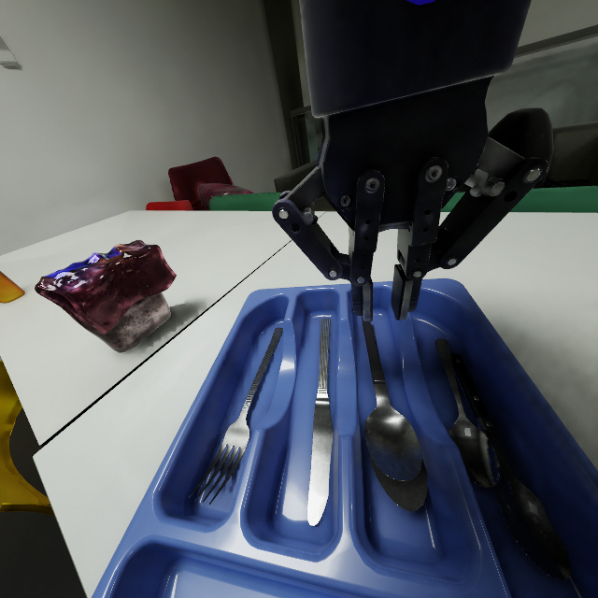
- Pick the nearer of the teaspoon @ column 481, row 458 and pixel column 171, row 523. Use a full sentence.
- Weighing the teaspoon @ column 481, row 458 against pixel column 171, row 523 for camera distance, the nearer is pixel column 171, row 523.
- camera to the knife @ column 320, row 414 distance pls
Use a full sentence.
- The knife @ column 320, row 414 is at a depth of 0.211 m.
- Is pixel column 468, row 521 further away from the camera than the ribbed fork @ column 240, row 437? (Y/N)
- N
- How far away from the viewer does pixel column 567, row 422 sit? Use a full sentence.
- The distance from the camera to pixel column 567, row 422 is 0.177 m.
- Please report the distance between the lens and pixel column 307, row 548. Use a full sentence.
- Along the camera's viewing axis, pixel column 307, row 548 is 0.124 m out.
